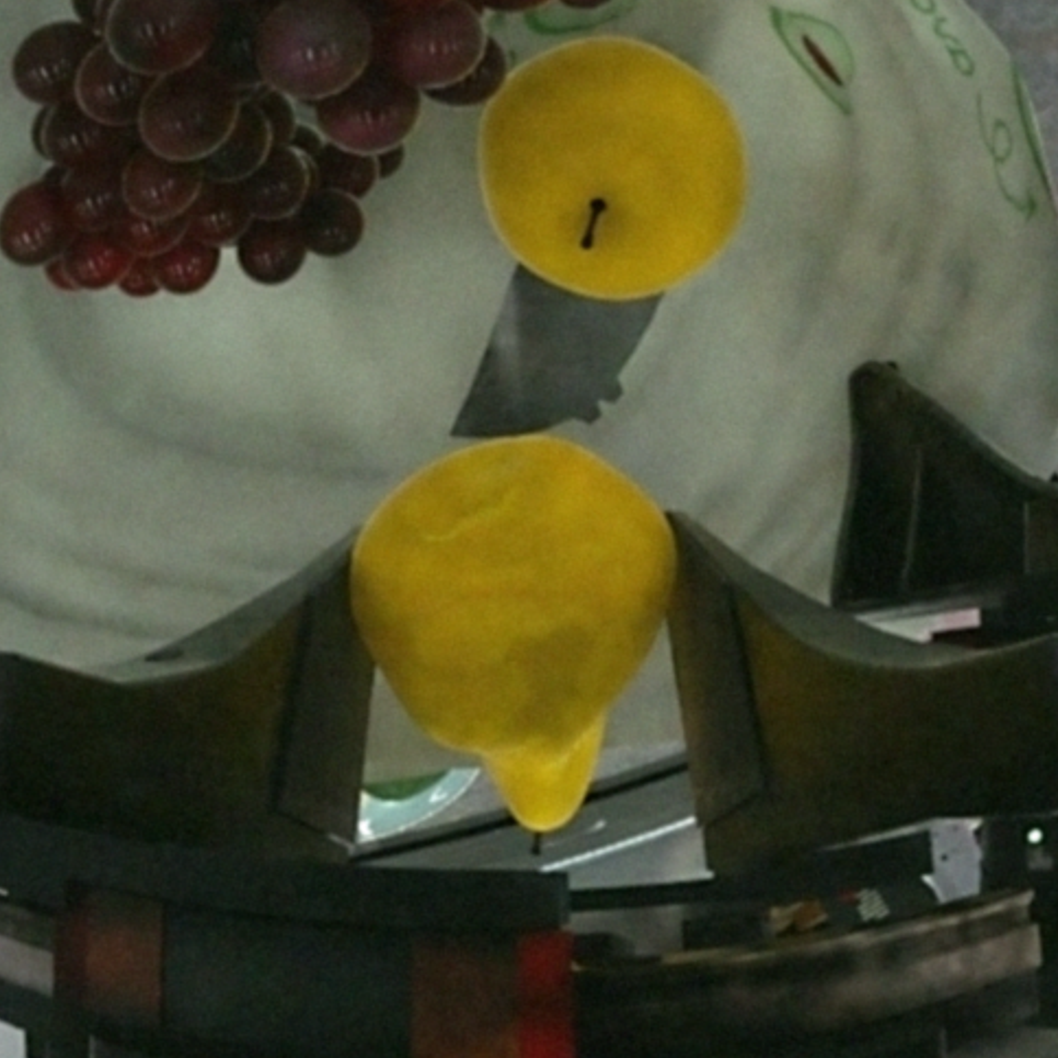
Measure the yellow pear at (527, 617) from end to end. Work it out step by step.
Actual size: about 6.1 cm
Edges: (413, 720), (654, 506)
Apparent size = sqrt((654 - 413)^2 + (720 - 506)^2) = 322 px
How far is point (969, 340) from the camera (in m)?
0.15
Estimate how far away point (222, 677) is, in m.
0.07
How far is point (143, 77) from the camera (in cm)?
8.1
